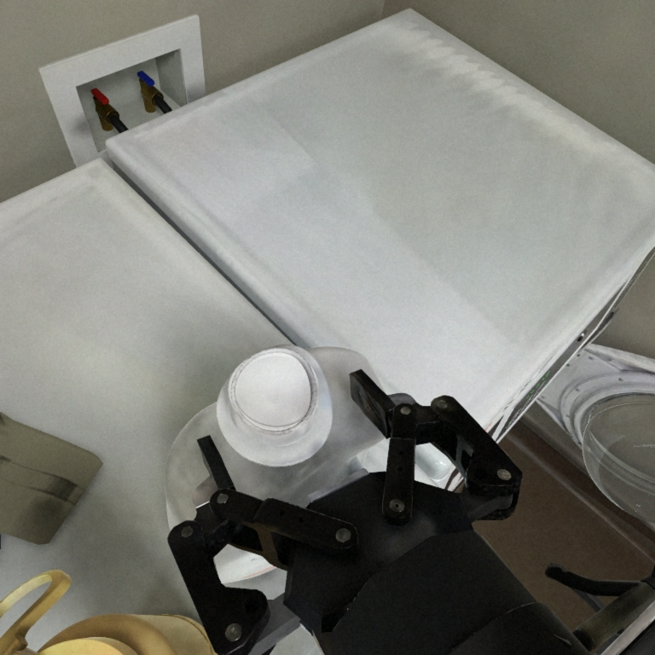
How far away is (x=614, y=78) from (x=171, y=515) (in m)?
1.035

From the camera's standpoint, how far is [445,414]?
245 mm

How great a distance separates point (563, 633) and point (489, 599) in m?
0.023

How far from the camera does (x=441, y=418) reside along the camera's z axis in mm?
245

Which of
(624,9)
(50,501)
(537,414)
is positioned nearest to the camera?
(50,501)

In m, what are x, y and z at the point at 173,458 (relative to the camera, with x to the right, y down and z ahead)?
(-0.096, 0.082, 0.310)

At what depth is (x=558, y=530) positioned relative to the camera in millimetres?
1654

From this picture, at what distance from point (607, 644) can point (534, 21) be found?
105.7cm

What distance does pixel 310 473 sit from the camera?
0.283 metres

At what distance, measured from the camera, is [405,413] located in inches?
9.77

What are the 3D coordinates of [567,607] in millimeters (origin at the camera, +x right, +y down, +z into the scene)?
(741, 865, 1536)

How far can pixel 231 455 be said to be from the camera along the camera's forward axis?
0.931 ft

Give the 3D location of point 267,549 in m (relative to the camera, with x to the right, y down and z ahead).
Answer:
(-0.026, 0.096, 0.216)

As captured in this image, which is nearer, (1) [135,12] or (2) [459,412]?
(2) [459,412]

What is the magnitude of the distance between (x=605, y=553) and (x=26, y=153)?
1.920 metres

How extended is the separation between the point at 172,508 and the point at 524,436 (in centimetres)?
164.1

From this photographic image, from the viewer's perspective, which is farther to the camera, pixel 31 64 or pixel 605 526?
pixel 605 526

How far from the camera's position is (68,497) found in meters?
0.470

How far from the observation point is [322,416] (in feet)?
0.859

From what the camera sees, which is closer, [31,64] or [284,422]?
[284,422]

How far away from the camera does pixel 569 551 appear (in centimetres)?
162.3

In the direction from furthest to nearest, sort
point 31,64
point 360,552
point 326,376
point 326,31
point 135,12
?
point 326,31 → point 135,12 → point 31,64 → point 326,376 → point 360,552

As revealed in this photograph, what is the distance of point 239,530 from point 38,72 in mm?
762
